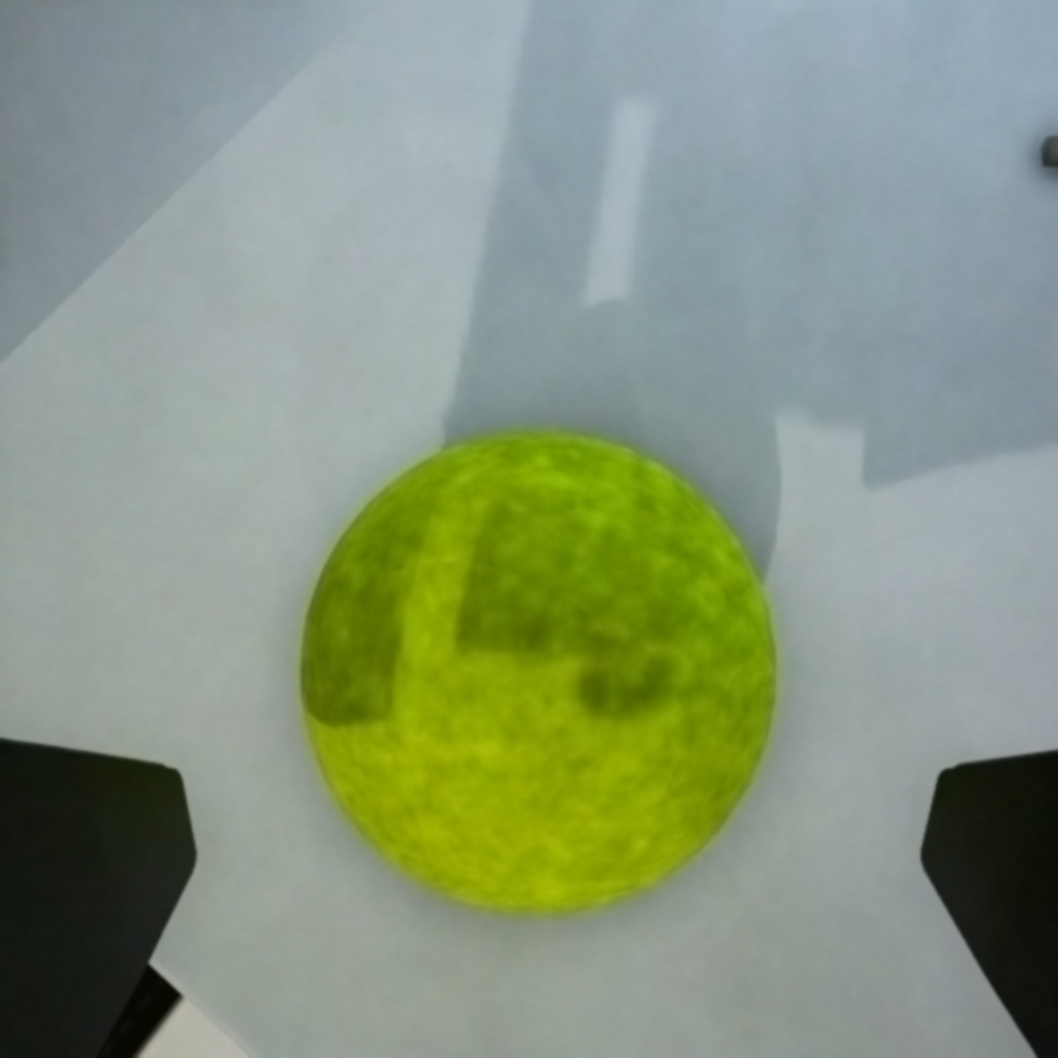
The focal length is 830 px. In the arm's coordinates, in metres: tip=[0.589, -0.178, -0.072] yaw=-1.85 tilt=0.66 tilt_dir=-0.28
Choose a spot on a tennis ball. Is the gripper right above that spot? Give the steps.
Tennis ball: at (496, 633)
Spot straight below the gripper: (556, 806)
Error right in the picture ≈ -0.006 m
Error up in the picture ≈ 0.017 m
Picture right, in the arm's axes = (cos(yaw), sin(yaw)) = (cos(-1.85), sin(-1.85)) = (-0.276, -0.961)
Picture up, in the arm's axes = (-sin(yaw), cos(yaw)) = (0.961, -0.276)
Move = error right · picture right + error up · picture up = -0.006 · (-0.276, -0.961) + 0.017 · (0.961, -0.276) = (0.018, 0.001) m
Goal = tip + move = (0.589, -0.178) + (0.018, 0.001) = (0.607, -0.177) m
Length of the move = √(0.018² + 0.001²) = 0.018 m
Lined up (within 0.02 m)? 0.018 < 0.02, so yes
